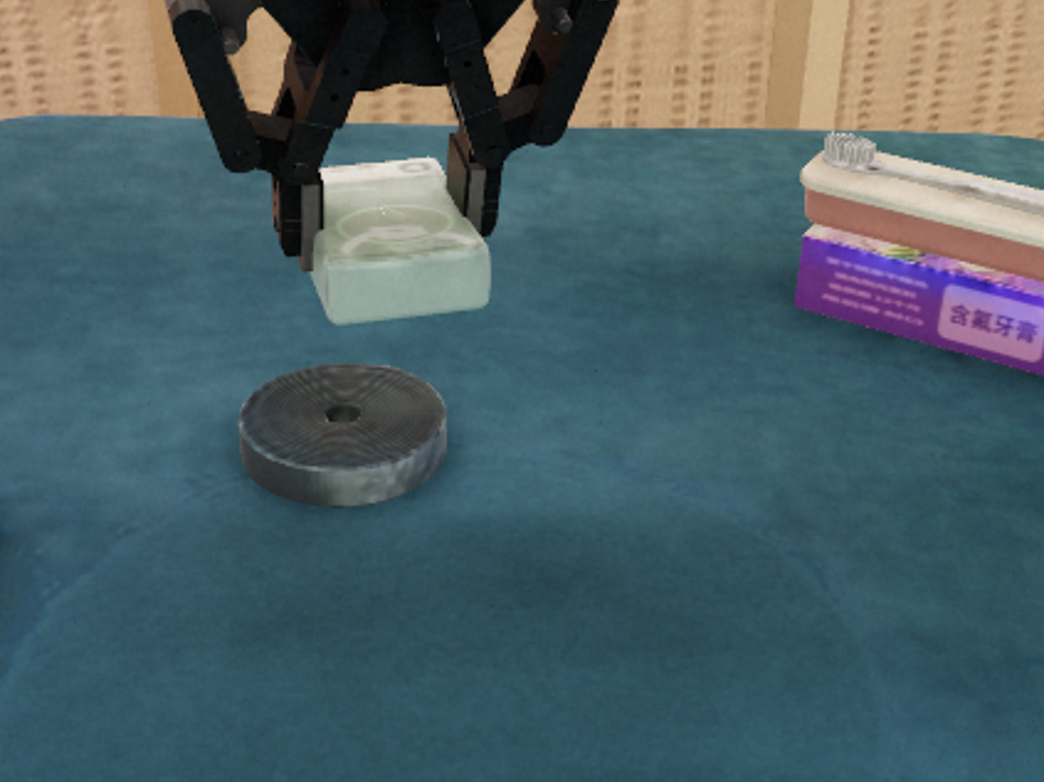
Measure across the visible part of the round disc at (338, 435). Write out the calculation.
True span ≈ 8.3 cm
Edges: (240, 435), (446, 435)
Span in pixels = 446 − 240 = 206 px
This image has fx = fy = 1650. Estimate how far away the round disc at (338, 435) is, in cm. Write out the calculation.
Depth = focal length × true span / span in pixels = 1650 × 8.3 / 206 = 66.5 cm
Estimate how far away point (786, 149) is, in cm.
100.1
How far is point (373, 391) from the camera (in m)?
0.70
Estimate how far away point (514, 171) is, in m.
0.95
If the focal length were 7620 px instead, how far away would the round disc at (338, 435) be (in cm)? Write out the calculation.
Depth = focal length × true span / span in pixels = 7620 × 8.3 / 206 = 307.0 cm
